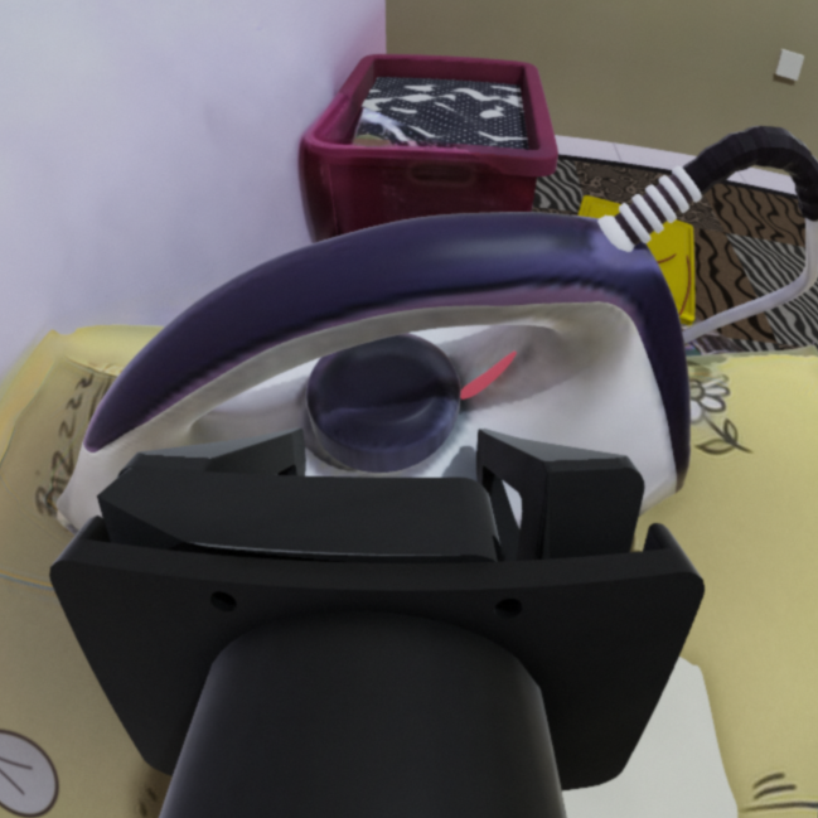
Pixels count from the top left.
How far is pixel <434, 358> from the end of the gripper fingers, in centimeters?
Answer:
3.4 centimeters
Pixel <282, 414> — how much sideways and how much up or down to line up, in centimeters?
Answer:
left 4.0 centimeters, up 0.1 centimeters
How far does the hand need to go straight ahead to be even with pixel <282, 414>, in centimeters?
Answer:
2.2 centimeters
In the photo, does pixel <319, 403> appear to the left of the hand?
Answer:
yes
